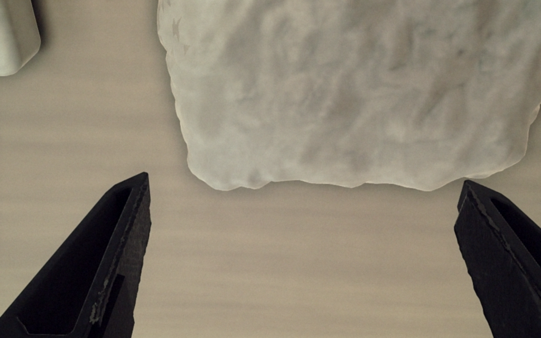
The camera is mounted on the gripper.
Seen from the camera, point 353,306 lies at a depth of 22.6 cm.
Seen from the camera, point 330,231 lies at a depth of 20.1 cm.
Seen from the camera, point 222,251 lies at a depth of 20.9 cm.
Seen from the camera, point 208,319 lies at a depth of 23.4 cm.
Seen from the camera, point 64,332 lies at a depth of 9.3 cm.
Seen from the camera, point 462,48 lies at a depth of 13.0 cm.
